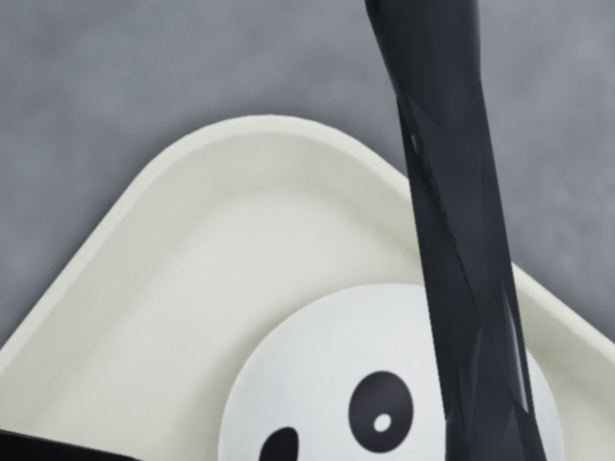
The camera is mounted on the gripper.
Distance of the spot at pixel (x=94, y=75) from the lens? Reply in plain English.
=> It's roughly 19.9 centimeters from the lens.
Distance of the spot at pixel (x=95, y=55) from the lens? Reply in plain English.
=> It's roughly 19.9 centimeters from the lens.
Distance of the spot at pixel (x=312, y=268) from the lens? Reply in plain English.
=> It's roughly 19.2 centimeters from the lens.
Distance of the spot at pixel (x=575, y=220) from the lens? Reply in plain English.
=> It's roughly 19.2 centimeters from the lens.
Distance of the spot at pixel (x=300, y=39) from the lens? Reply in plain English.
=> It's roughly 19.6 centimeters from the lens.
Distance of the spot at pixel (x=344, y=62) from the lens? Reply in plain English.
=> It's roughly 19.5 centimeters from the lens.
